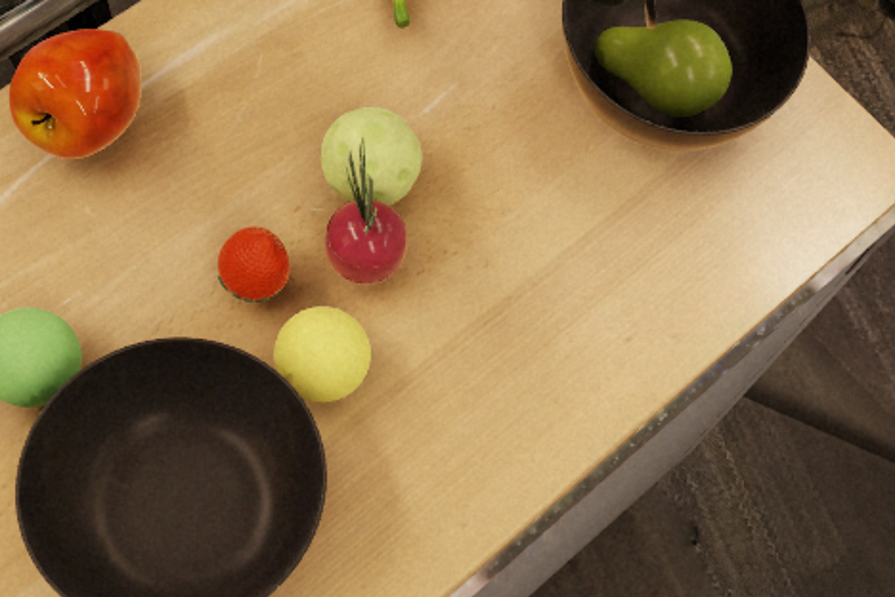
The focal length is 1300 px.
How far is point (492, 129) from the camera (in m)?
0.903
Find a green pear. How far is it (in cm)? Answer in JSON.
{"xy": [681, 58], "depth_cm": 86.2}
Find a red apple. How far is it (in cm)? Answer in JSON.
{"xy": [64, 71], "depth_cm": 79.9}
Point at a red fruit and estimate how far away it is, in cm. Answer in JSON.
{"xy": [241, 263], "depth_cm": 80.0}
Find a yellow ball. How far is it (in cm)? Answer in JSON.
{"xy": [312, 360], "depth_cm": 77.4}
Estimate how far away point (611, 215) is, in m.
0.890
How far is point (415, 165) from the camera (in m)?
0.837
